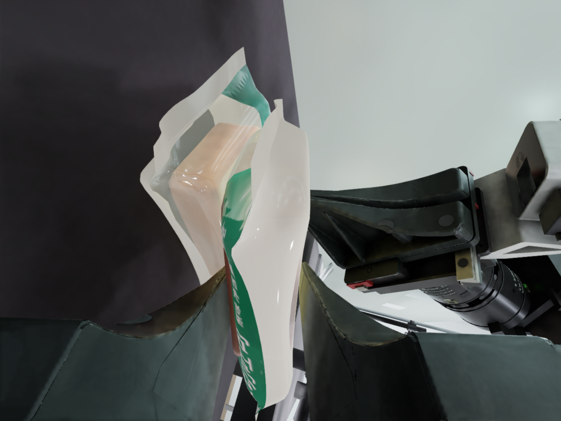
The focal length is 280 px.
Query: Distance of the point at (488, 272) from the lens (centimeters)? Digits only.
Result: 20.2
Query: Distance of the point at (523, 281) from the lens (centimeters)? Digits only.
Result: 23.6
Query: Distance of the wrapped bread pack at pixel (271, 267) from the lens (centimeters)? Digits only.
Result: 9.4
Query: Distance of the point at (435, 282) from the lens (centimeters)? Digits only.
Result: 17.9
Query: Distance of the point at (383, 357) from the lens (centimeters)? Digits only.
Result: 4.3
